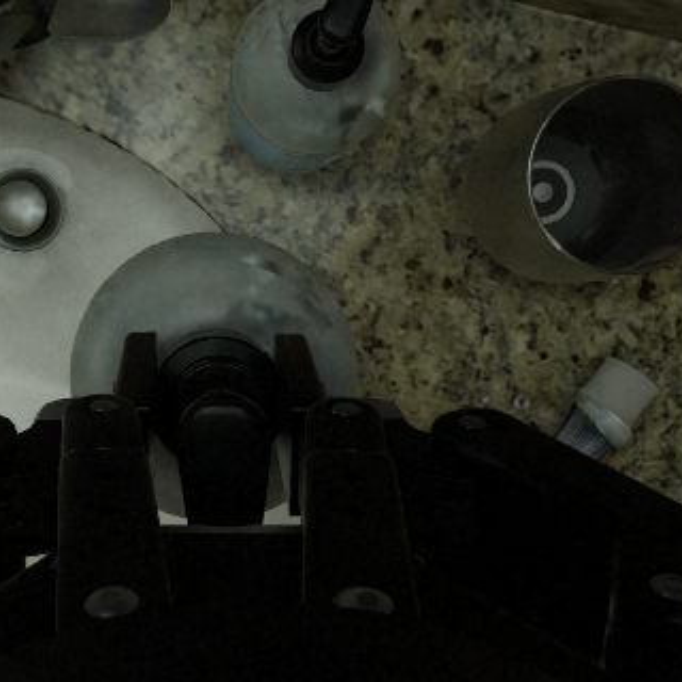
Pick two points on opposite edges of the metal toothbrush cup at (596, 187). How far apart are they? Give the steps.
Actual span: about 7.9 cm
Opposite edges: (575, 83), (615, 278)
Span in the image = sqrt((615 - 575)^2 + (278 - 83)^2) = 199 px
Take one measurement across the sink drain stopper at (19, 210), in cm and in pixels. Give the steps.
Actual span: about 3.6 cm
Opposite edges: (19, 181), (19, 236)
Span in the image = 236 - 181 = 55 px
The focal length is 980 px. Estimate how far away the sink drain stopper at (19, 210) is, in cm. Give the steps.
Distance from the camera = focal length * actual span / span in the image = 980 * 3.6 / 55 = 64.1 cm
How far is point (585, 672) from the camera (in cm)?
10.0
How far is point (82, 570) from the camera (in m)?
0.105
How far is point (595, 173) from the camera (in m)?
0.483
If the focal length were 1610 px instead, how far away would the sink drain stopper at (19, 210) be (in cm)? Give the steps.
Distance from the camera = focal length * actual span / span in the image = 1610 * 3.6 / 55 = 105.4 cm
